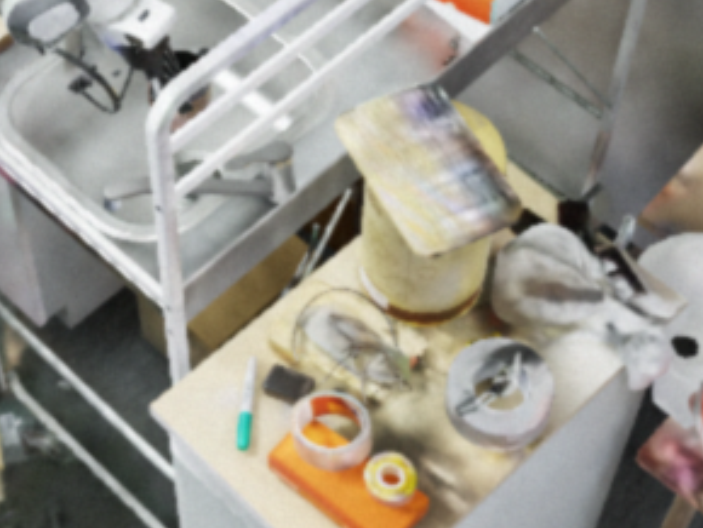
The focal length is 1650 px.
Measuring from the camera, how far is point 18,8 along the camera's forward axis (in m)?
2.146

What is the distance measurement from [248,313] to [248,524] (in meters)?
0.877

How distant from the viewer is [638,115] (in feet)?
10.475

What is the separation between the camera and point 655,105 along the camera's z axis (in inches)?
123.55

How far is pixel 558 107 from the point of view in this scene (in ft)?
11.014

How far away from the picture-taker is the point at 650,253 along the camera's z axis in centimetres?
243.6

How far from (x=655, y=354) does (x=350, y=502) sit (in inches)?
18.54

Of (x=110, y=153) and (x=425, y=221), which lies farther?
(x=110, y=153)

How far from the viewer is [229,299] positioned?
312.7 centimetres

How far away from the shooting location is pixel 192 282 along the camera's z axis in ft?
7.358

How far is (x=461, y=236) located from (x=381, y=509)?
1.206ft

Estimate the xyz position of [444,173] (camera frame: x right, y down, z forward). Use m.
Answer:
(0.116, -0.114, 2.065)

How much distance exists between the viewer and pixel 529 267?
2318 mm

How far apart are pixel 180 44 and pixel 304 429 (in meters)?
0.835

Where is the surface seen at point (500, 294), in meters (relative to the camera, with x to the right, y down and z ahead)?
(0.207, 0.042, 2.303)
